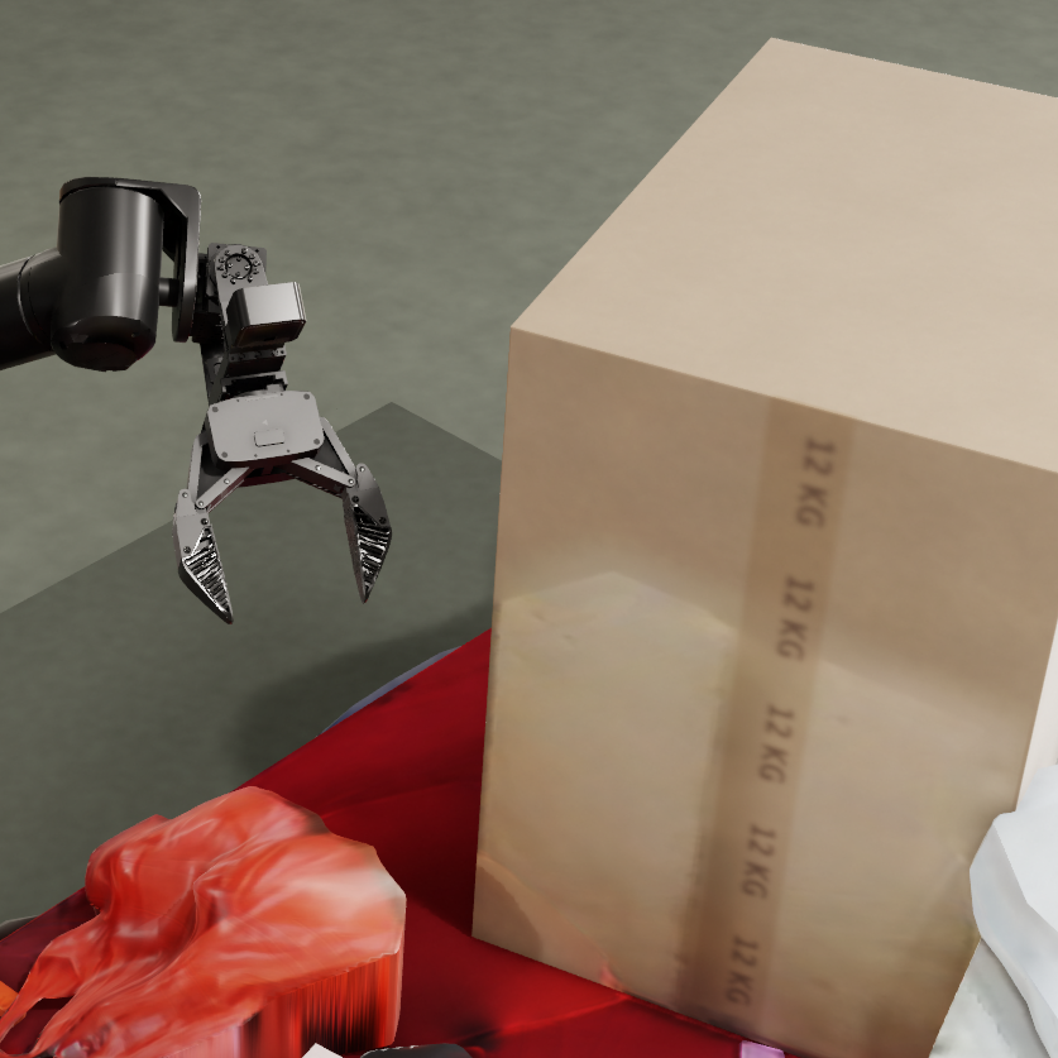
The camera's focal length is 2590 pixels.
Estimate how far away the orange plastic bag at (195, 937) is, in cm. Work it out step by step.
True size ≈ 27.5 cm
Endpoints: (34, 963), (405, 905)
Size in the image = √((405 - 34)² + (963 - 905)²) = 376 px
Distance from the camera = focal length · true size / size in the image = 2590 · 27.5 / 376 = 189.4 cm
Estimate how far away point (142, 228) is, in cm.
186.0
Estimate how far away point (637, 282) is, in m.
1.646
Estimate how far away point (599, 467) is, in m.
1.624
